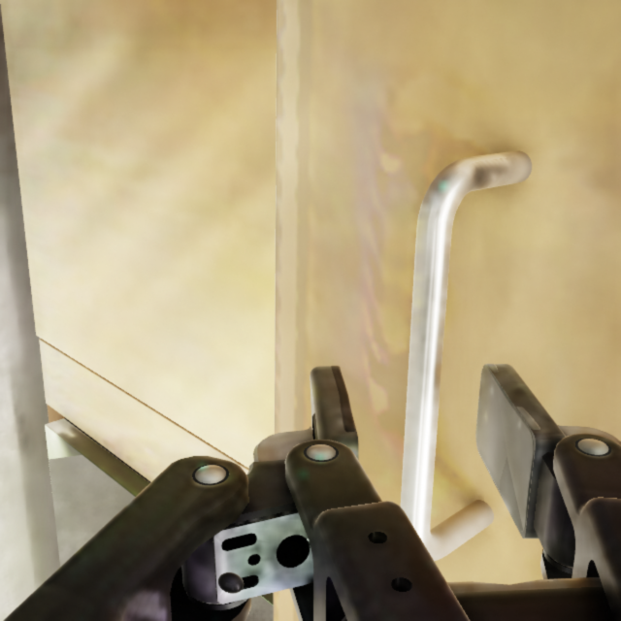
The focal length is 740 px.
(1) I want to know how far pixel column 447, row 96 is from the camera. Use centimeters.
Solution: The depth is 19.9 cm.
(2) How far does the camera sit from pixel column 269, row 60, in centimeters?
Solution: It's about 45.4 cm away.
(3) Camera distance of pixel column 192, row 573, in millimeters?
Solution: The depth is 119 mm.
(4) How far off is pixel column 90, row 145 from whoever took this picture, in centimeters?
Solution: It's about 64.0 cm away.
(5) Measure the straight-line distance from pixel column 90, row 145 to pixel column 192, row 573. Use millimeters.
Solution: They're about 579 mm apart.
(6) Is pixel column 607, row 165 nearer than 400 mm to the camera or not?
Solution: yes
